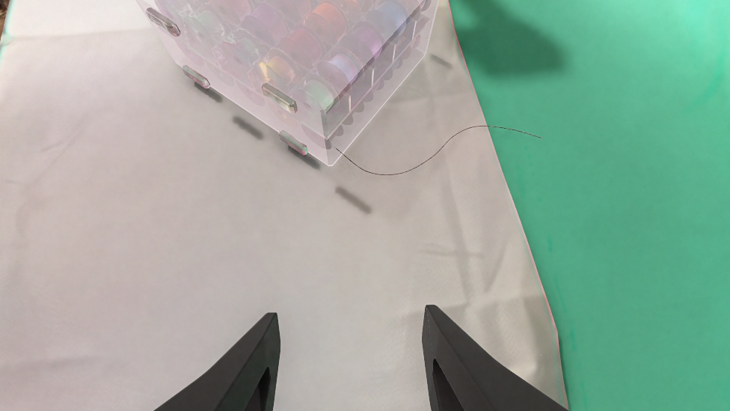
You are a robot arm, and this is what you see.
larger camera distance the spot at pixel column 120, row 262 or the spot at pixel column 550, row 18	The spot at pixel column 550, row 18.
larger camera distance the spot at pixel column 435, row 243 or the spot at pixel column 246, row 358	The spot at pixel column 435, row 243.
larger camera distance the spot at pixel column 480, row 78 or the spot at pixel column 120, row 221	The spot at pixel column 480, row 78.
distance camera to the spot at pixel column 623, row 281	19.0 cm.
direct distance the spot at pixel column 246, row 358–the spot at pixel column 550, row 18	27.4 cm.
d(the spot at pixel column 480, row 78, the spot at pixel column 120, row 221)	21.8 cm.
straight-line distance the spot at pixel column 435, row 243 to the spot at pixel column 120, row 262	15.7 cm.
